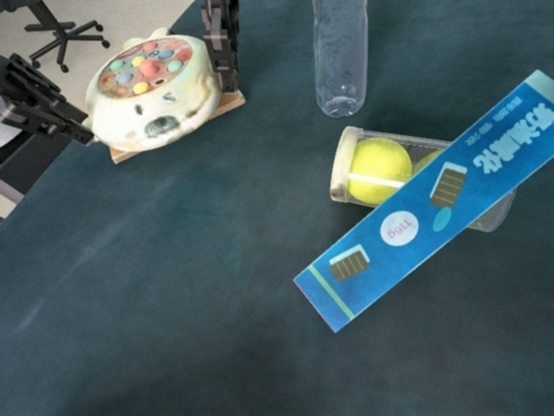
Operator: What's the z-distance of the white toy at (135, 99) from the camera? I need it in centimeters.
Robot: Around 37.3 cm.
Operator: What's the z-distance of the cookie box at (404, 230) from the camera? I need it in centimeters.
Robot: Around 20.7 cm.
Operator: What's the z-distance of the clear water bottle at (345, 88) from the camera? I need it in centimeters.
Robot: Around 35.3 cm.
